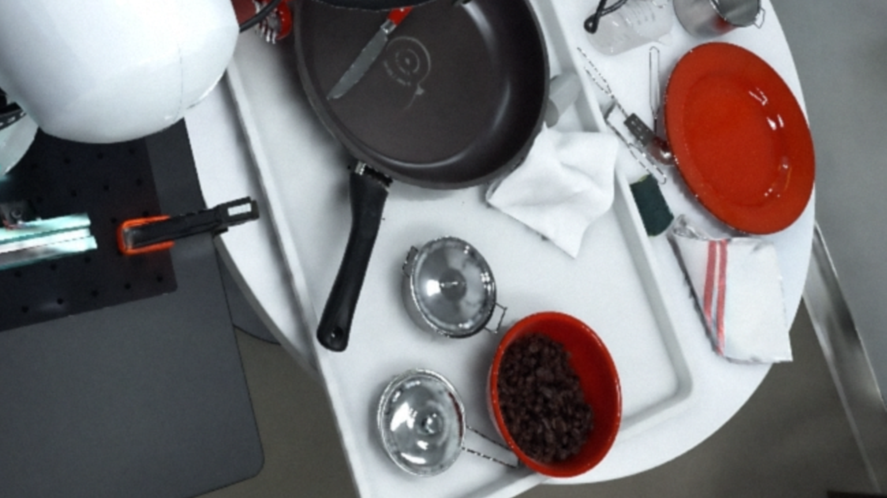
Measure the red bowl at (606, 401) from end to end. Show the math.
Physical size: about 16.2 cm
Edges: (518, 322), (592, 469)
Size in pixels = sqrt((592 - 518)^2 + (469 - 322)^2) = 165 px
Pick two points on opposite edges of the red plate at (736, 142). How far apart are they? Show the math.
Physical size: about 25.7 cm
Edges: (693, 47), (784, 229)
Size in pixels = sqrt((784 - 693)^2 + (229 - 47)^2) = 203 px
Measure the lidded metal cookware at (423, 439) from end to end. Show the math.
Physical size: about 9.5 cm
Edges: (423, 374), (423, 477)
Size in pixels = 477 - 374 = 103 px
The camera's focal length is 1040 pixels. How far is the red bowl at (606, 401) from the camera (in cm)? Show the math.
Depth = focal length * physical size / size in pixels = 1040 * 16.2 / 165 = 102.1 cm
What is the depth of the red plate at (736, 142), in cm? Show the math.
Depth = focal length * physical size / size in pixels = 1040 * 25.7 / 203 = 131.7 cm
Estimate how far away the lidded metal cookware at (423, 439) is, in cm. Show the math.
Depth = focal length * physical size / size in pixels = 1040 * 9.5 / 103 = 95.9 cm
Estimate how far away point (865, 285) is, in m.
2.247
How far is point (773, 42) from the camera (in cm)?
145.7
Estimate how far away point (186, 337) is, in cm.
79.6
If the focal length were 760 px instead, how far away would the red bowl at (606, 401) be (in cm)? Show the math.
Depth = focal length * physical size / size in pixels = 760 * 16.2 / 165 = 74.6 cm
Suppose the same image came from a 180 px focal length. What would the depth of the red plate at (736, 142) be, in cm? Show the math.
Depth = focal length * physical size / size in pixels = 180 * 25.7 / 203 = 22.8 cm
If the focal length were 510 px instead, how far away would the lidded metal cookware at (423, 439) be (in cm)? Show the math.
Depth = focal length * physical size / size in pixels = 510 * 9.5 / 103 = 47.0 cm
